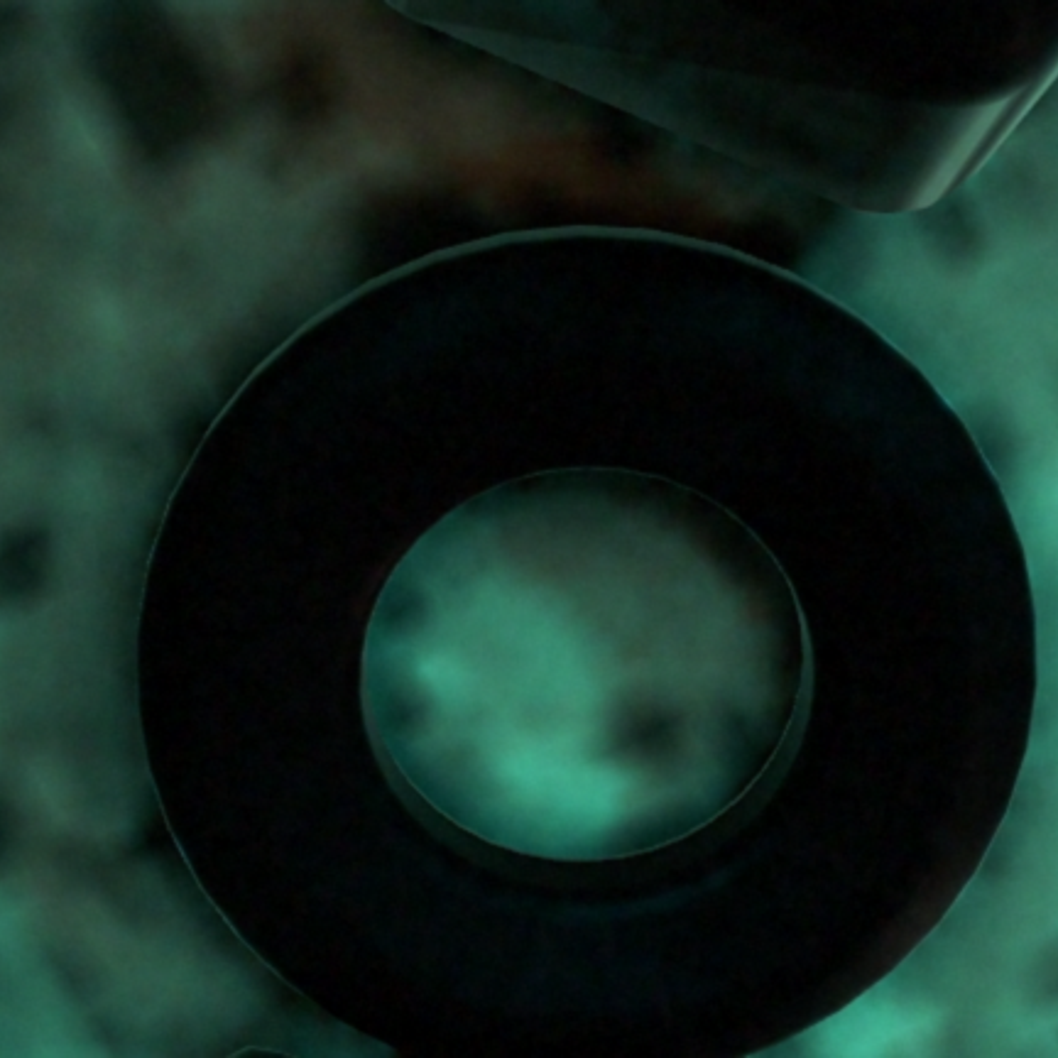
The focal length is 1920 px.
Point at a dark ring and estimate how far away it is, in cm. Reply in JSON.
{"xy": [880, 824], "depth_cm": 12.7}
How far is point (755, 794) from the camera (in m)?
0.13
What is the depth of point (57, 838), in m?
0.14
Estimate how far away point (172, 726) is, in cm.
12.5
